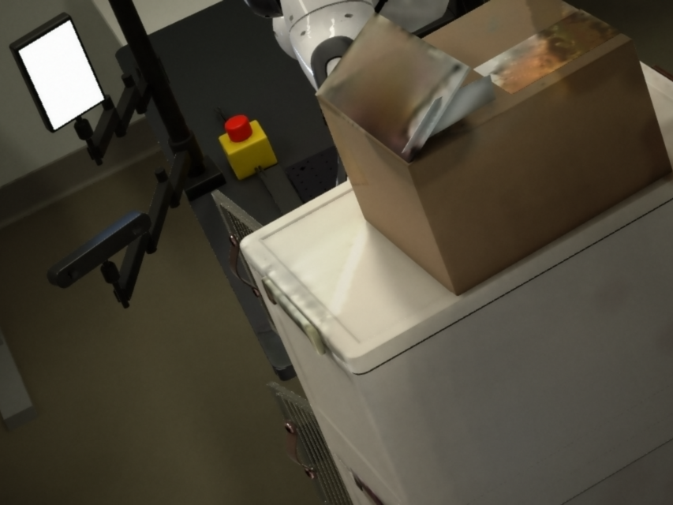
Taking depth into account, what's the distance between the emergency stop button near [256, 150] and point [109, 137]? Tell me briefly.
=> My estimate is 1.1 feet.
From the camera's point of view, is the cardboard box near [474, 174] or the emergency stop button near [256, 150] farther away? Tell me briefly.
=> It would be the emergency stop button.
i need the depth for point [335, 436]
Tell me briefly.
=> 8.2 feet, roughly.
